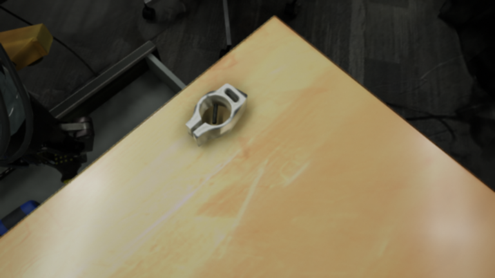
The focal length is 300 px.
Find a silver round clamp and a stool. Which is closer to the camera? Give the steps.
Silver round clamp: at (217, 98), depth: about 24.8 cm
Stool: at (227, 28), depth: about 123.0 cm
Depths: 24.8 < 123.0
Answer: silver round clamp
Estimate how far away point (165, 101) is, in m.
0.565
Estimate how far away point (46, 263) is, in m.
0.208
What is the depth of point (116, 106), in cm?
55.4
